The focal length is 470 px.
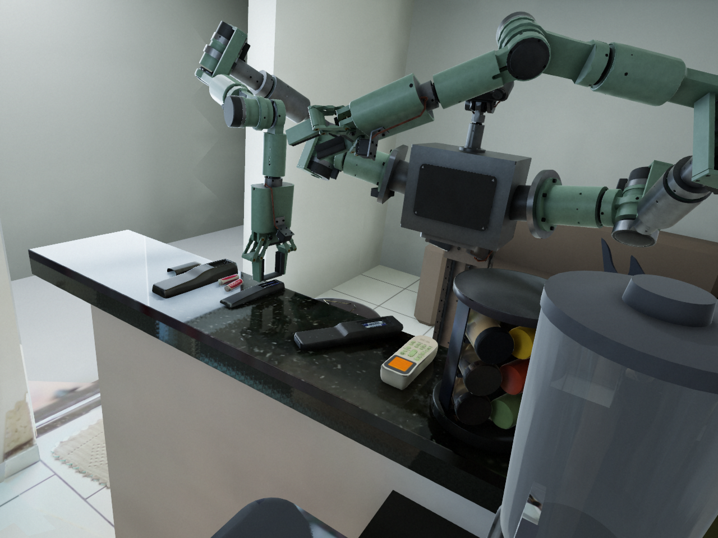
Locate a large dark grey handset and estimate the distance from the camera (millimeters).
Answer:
(230, 268), 1076 millimeters

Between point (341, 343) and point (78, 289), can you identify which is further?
point (78, 289)

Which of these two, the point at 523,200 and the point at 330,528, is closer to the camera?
the point at 330,528

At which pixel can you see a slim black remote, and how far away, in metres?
[261,292], 0.995 metres

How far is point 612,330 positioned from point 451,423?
366 millimetres

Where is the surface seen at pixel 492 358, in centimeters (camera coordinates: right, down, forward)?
(16.5, 11.1, 57.7)

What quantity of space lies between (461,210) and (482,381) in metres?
0.67

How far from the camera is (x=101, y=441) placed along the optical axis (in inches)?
80.34

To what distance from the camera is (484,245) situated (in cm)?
117.8

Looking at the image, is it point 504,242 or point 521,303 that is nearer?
point 521,303

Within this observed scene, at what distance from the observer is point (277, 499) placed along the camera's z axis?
1.128 feet

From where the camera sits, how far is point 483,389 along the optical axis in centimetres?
59.7

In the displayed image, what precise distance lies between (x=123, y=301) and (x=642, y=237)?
3.485ft

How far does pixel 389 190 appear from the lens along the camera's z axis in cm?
133.9

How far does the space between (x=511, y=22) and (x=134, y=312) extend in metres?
0.83

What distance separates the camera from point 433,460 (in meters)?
0.64

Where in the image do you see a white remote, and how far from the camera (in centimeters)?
(406, 371), 73.6 centimeters

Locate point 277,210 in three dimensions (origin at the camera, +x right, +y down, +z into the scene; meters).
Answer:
(-0.167, -0.119, 0.956)

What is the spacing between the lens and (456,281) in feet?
2.08

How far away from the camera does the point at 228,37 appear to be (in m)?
1.05
